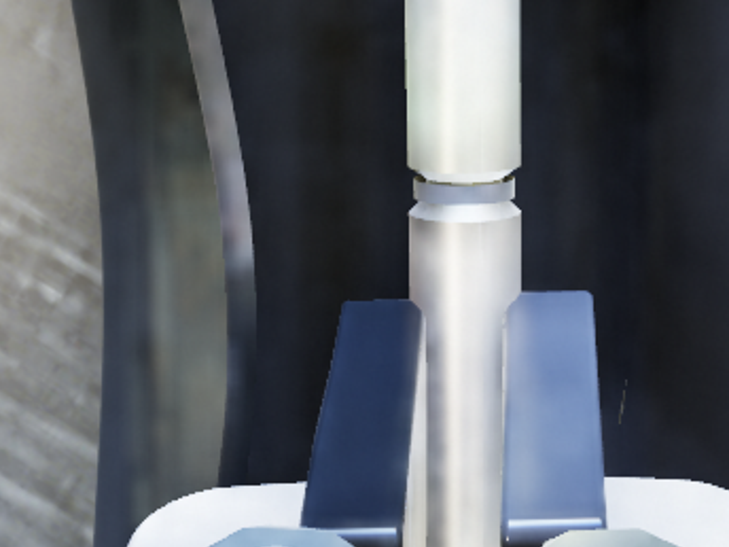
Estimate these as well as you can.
From where the picture was taken, the surface at (342, 361) is about 13.7 centimeters away.
Weighing the surface at (217, 469) against the surface at (560, 58) for camera distance, the nearer is the surface at (217, 469).
The distance from the camera to the surface at (717, 391) is 17.9 centimeters.
